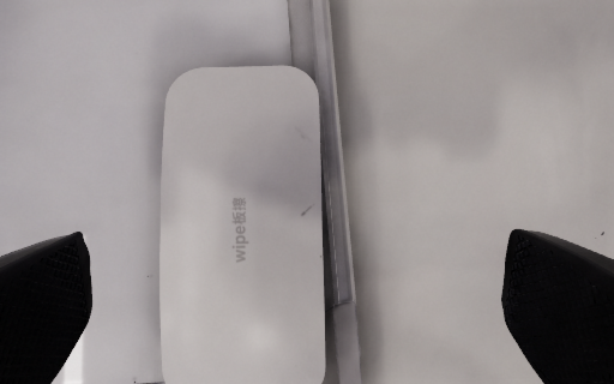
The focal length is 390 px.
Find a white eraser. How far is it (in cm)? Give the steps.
Position in the image: (253, 213)
Edge pixels: (160, 224), (322, 224)
Size in the image = 322 - 160 = 162 px
Real size: about 5.9 cm
Depth = focal length * real size / size in the image = 390 * 5.9 / 162 = 14.2 cm
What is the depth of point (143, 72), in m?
0.178
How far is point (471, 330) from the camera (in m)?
0.179
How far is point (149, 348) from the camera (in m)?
0.166
